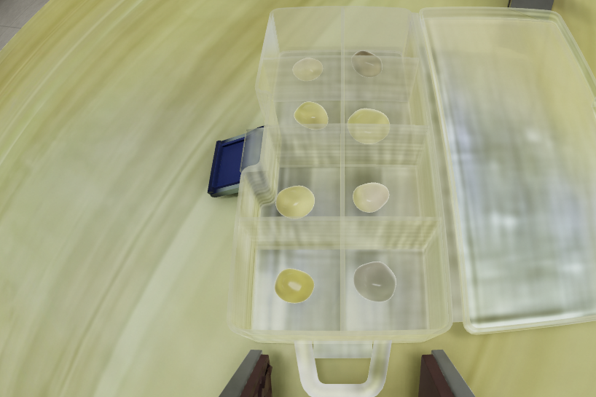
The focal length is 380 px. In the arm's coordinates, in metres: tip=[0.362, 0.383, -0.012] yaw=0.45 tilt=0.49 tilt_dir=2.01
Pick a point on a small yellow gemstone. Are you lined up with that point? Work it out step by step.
Small yellow gemstone: pixel (296, 289)
Going straight down, the gripper lands at: (346, 384)
Error right in the image: about -0.015 m
Error up in the image: about 0.031 m
Image right, in the arm's axes = (cos(yaw), sin(yaw)) = (cos(0.45), sin(0.45)) = (0.900, 0.435)
Image up, in the arm's axes = (-sin(yaw), cos(yaw)) = (-0.435, 0.900)
Move = error right * image right + error up * image up = -0.015 * (0.900, 0.435) + 0.031 * (-0.435, 0.900) = (-0.027, 0.021) m
Target = tip + move = (0.362, 0.383) + (-0.027, 0.021) = (0.335, 0.404) m
Distance to move = sqrt((-0.027)^2 + 0.021^2) = 0.034 m
Lined up (within 0.02 m)? 0.034 >= 0.02, so no
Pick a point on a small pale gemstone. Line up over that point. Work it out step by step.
Small pale gemstone: pixel (374, 199)
Going straight down, the gripper lands at: (346, 384)
Error right in the image: about 0.010 m
Error up in the image: about 0.063 m
Image right, in the arm's axes = (cos(yaw), sin(yaw)) = (cos(0.45), sin(0.45)) = (0.900, 0.435)
Image up, in the arm's axes = (-sin(yaw), cos(yaw)) = (-0.435, 0.900)
Move = error right * image right + error up * image up = 0.010 * (0.900, 0.435) + 0.063 * (-0.435, 0.900) = (-0.018, 0.061) m
Target = tip + move = (0.362, 0.383) + (-0.018, 0.061) = (0.344, 0.444) m
Distance to move = sqrt((-0.018)^2 + 0.061^2) = 0.064 m
Lined up before moving (within 0.02 m)? 0.064 >= 0.02, so no
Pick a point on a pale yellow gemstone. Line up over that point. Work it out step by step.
Pale yellow gemstone: pixel (289, 202)
Going straight down, the gripper lands at: (346, 384)
Error right in the image: about -0.020 m
Error up in the image: about 0.062 m
Image right, in the arm's axes = (cos(yaw), sin(yaw)) = (cos(0.45), sin(0.45)) = (0.900, 0.435)
Image up, in the arm's axes = (-sin(yaw), cos(yaw)) = (-0.435, 0.900)
Move = error right * image right + error up * image up = -0.020 * (0.900, 0.435) + 0.062 * (-0.435, 0.900) = (-0.045, 0.047) m
Target = tip + move = (0.362, 0.383) + (-0.045, 0.047) = (0.317, 0.430) m
Distance to move = sqrt((-0.045)^2 + 0.047^2) = 0.065 m
Lined up before moving (within 0.02 m)? 0.065 >= 0.02, so no
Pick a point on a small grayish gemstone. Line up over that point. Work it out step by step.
Small grayish gemstone: pixel (379, 289)
Going straight down, the gripper lands at: (346, 384)
Error right in the image: about 0.011 m
Error up in the image: about 0.030 m
Image right, in the arm's axes = (cos(yaw), sin(yaw)) = (cos(0.45), sin(0.45)) = (0.900, 0.435)
Image up, in the arm's axes = (-sin(yaw), cos(yaw)) = (-0.435, 0.900)
Move = error right * image right + error up * image up = 0.011 * (0.900, 0.435) + 0.030 * (-0.435, 0.900) = (-0.003, 0.032) m
Target = tip + move = (0.362, 0.383) + (-0.003, 0.032) = (0.359, 0.415) m
Distance to move = sqrt((-0.003)^2 + 0.032^2) = 0.032 m
Lined up before moving (within 0.02 m)? 0.032 >= 0.02, so no
